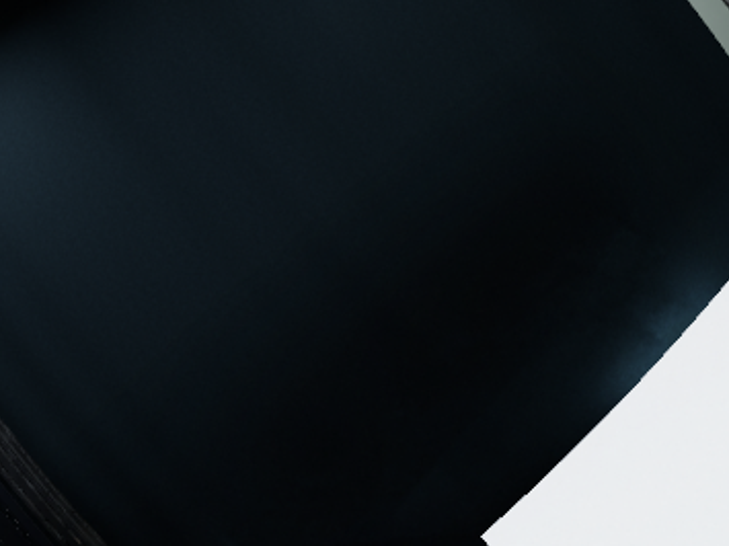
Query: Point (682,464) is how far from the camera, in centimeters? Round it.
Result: ~50 centimeters
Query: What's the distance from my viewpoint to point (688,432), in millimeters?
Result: ~538 millimeters
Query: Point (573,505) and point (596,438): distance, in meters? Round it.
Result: ~0.11 meters
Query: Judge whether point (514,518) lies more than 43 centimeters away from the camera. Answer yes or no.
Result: yes
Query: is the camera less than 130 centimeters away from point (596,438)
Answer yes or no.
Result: yes
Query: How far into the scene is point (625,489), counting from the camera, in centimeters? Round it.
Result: ~54 centimeters
